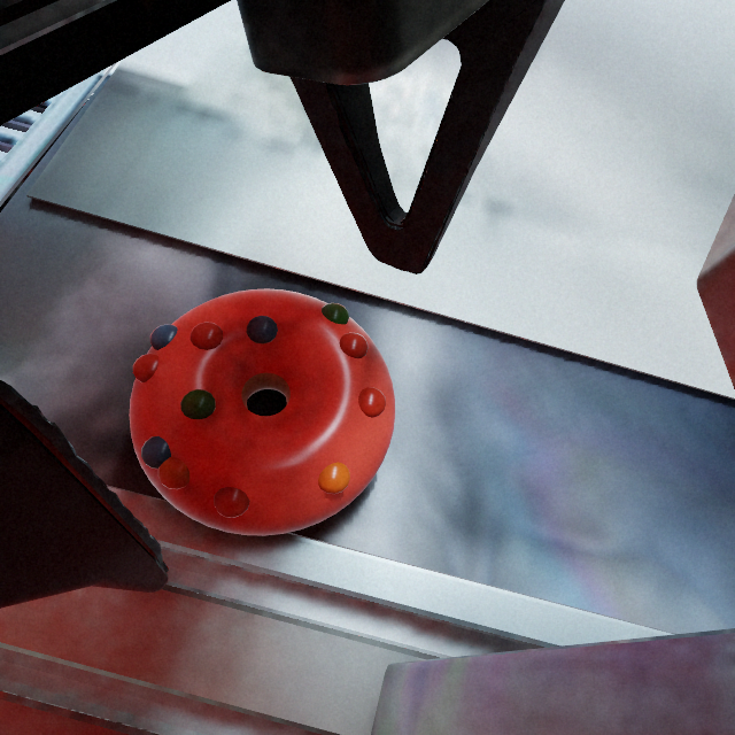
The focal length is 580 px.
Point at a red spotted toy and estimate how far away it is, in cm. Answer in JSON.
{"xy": [199, 400], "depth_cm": 13.6}
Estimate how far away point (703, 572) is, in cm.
15.8
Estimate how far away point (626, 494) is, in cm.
16.7
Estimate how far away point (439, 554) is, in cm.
15.2
